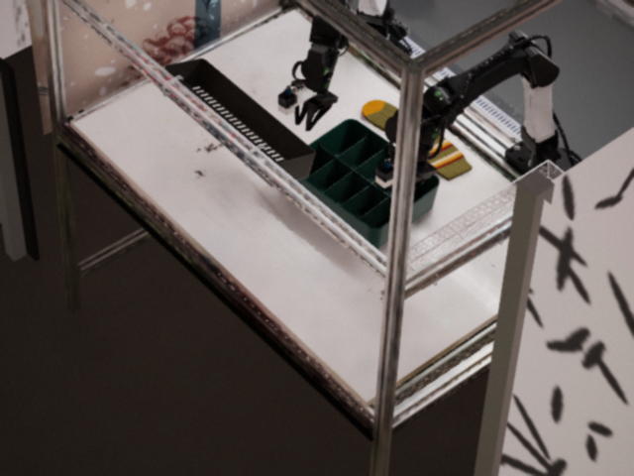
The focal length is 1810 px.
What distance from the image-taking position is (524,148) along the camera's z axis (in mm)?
4408

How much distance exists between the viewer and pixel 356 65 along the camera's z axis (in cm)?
463.7

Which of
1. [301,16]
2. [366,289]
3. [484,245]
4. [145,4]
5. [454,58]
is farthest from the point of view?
[301,16]

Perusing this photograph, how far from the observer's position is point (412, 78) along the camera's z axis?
3.149 metres

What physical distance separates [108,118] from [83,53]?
172 millimetres

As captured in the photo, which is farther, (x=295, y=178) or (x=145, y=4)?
(x=145, y=4)

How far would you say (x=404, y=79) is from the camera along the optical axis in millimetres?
3170

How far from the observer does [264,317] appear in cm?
411.7

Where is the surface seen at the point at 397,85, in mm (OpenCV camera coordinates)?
(206, -388, 4619)

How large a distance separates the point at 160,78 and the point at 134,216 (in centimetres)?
51.4

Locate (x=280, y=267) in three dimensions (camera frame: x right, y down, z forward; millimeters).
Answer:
(-83, 67, 4169)

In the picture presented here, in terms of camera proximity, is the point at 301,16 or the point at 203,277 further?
the point at 301,16

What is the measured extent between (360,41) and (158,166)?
1250 mm

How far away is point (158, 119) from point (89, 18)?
45.6cm

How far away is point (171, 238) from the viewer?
4289 mm

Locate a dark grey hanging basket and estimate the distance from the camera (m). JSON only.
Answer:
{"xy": [247, 115], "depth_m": 4.012}

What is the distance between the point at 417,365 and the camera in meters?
3.984

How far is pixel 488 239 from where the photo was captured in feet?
12.233
